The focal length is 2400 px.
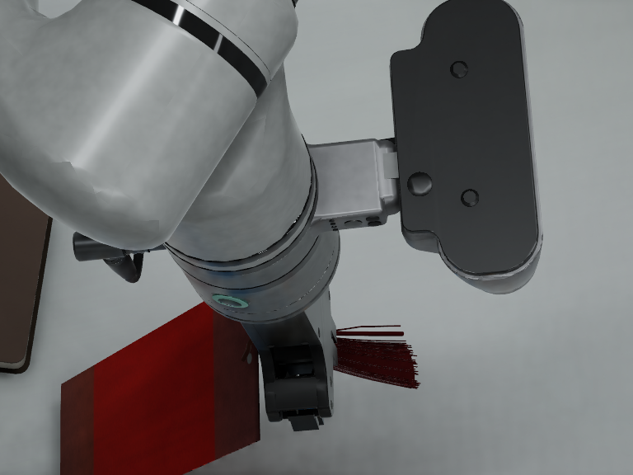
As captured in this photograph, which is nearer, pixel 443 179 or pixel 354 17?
pixel 443 179

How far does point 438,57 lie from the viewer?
0.799m

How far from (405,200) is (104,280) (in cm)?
44.4

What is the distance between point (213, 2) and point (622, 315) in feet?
1.918

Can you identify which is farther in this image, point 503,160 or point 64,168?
point 503,160

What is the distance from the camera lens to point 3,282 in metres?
1.186

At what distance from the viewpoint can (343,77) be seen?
4.081ft

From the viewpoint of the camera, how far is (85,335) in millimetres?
1198

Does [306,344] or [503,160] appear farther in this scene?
[306,344]

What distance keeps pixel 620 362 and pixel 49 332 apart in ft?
0.934

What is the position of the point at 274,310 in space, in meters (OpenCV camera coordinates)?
(-0.015, 0.025, 0.835)

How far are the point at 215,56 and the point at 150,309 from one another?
554 mm

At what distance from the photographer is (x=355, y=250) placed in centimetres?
121.4

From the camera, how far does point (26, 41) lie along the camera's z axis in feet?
2.196

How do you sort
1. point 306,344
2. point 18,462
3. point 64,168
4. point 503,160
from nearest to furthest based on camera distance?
point 64,168 < point 503,160 < point 306,344 < point 18,462

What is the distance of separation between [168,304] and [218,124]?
0.544m

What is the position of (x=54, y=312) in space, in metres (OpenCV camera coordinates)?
(-0.131, 0.037, 1.202)

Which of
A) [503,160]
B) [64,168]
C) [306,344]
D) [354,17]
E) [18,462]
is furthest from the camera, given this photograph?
[354,17]

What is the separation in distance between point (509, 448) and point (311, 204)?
425mm

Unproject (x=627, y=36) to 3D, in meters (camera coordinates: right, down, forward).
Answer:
(0.163, -0.105, 1.253)

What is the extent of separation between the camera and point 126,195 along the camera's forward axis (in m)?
0.651

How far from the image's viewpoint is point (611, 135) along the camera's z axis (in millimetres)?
1235

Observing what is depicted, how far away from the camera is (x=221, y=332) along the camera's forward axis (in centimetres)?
100.4
